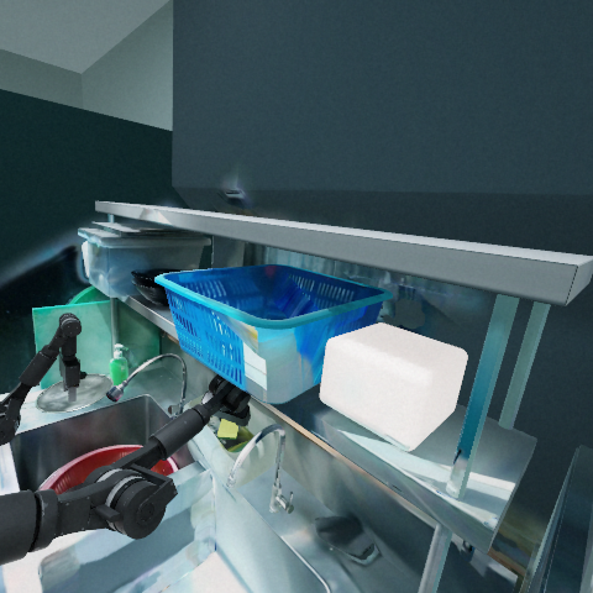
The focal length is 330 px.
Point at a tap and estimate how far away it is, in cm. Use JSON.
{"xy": [276, 504], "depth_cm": 88.6}
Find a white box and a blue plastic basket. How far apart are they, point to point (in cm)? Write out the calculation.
White box: pixel (374, 362), depth ≈ 50.4 cm
Blue plastic basket: pixel (245, 339), depth ≈ 53.7 cm
Difference across the image ≈ 20.4 cm
Depth difference = 53.7 − 50.4 = 3.3 cm
Straight-line distance = √(difference across the image² + depth difference²) = √(20.4² + 3.3²) = 20.7 cm
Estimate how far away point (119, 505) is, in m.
0.507
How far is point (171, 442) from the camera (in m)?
0.685
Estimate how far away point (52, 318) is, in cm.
127.0
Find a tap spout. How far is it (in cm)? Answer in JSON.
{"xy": [115, 393], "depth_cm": 103.1}
